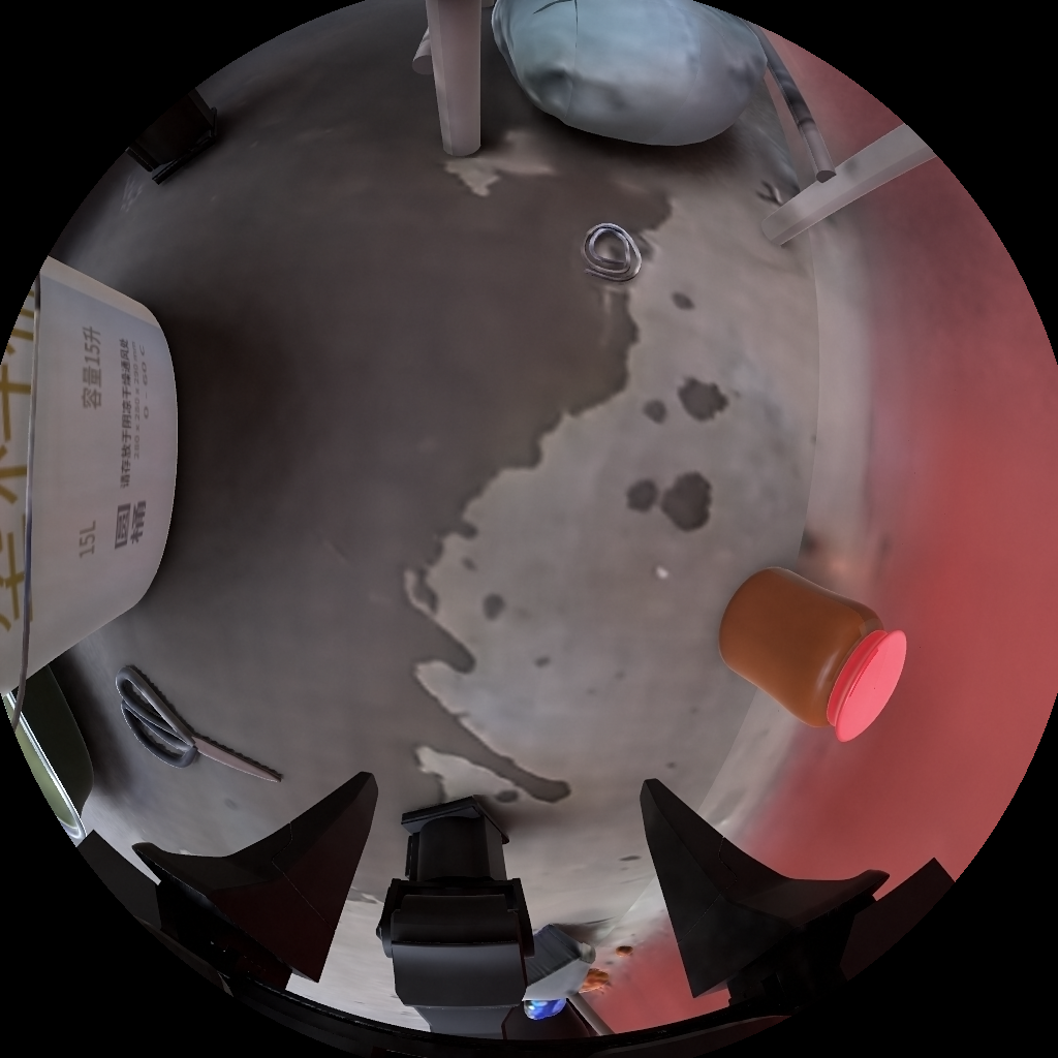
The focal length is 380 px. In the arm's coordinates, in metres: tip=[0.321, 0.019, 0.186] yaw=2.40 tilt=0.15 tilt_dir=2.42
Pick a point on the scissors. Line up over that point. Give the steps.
Scissors: pixel (165, 722)
Going straight down, the gripper lands at: (486, 640)
Error right in the picture ~ -0.275 m
Error up in the picture ~ -0.088 m
Picture right, in the arm's axes = (cos(yaw), sin(yaw)) = (cos(2.40), sin(2.40)) = (-0.737, 0.675)
Picture up, in the arm's axes = (-sin(yaw), cos(yaw)) = (-0.675, -0.737)
Move = error right * picture right + error up * picture up = -0.275 * (-0.737, 0.675) + (-0.088) * (-0.675, -0.737) = (0.262, -0.121) m
Goal = tip + move = (0.321, 0.019) + (0.262, -0.121) = (0.583, -0.102) m
Length of the move = sqrt(0.262**2 + (-0.121)**2) = 0.289 m
Lined up before moving (within 0.02 m)? 0.289 >= 0.02, so no
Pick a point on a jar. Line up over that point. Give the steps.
Jar: pixel (799, 667)
Going straight down, the gripper lands at: (486, 640)
Error right in the picture ~ 0.162 m
Error up in the picture ~ -0.002 m
Picture right, in the arm's axes = (cos(yaw), sin(yaw)) = (cos(2.40), sin(2.40)) = (-0.737, 0.675)
Picture up, in the arm's axes = (-sin(yaw), cos(yaw)) = (-0.675, -0.737)
Move = error right * picture right + error up * picture up = 0.162 * (-0.737, 0.675) + (-0.002) * (-0.675, -0.737) = (-0.118, 0.111) m
Goal = tip + move = (0.321, 0.019) + (-0.118, 0.111) = (0.203, 0.130) m
Length of the move = sqrt((-0.118)**2 + 0.111**2) = 0.162 m
Lined up before moving (within 0.02 m)? 0.162 >= 0.02, so no
